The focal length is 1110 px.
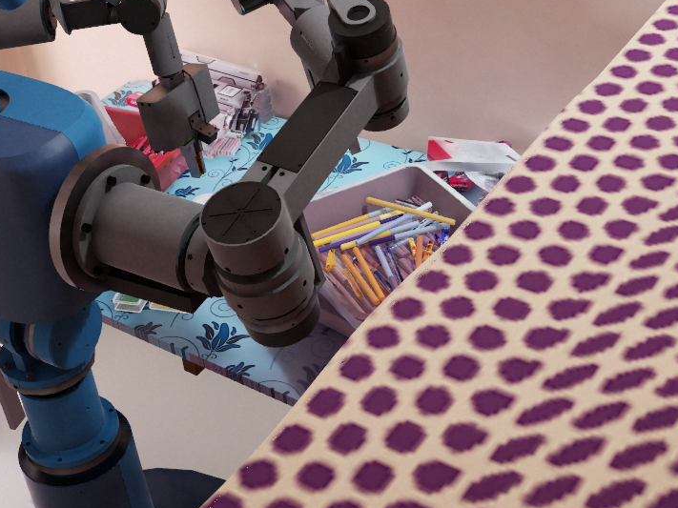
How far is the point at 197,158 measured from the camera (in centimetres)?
175.2

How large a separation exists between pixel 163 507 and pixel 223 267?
1000mm

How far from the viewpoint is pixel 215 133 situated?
1.704 m

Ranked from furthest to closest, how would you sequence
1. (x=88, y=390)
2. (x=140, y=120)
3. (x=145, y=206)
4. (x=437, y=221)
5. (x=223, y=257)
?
(x=140, y=120)
(x=437, y=221)
(x=88, y=390)
(x=145, y=206)
(x=223, y=257)

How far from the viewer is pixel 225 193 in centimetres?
107.9

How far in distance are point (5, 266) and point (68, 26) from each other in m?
0.488

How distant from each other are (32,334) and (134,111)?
2.398ft

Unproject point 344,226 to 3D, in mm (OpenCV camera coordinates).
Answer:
(8, -40, 1609)

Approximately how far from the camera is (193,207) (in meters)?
1.147

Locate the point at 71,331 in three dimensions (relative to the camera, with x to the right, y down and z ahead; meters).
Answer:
(-0.336, 0.097, 1.384)

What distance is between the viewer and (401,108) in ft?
3.965

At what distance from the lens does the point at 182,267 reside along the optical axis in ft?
3.751

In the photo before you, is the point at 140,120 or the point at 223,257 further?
the point at 140,120

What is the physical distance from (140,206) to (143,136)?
0.883m

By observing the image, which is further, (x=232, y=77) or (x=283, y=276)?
(x=232, y=77)

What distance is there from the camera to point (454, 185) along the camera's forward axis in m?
1.839

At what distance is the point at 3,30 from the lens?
61.30 inches

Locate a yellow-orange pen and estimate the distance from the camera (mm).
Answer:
(376, 213), 1622 mm
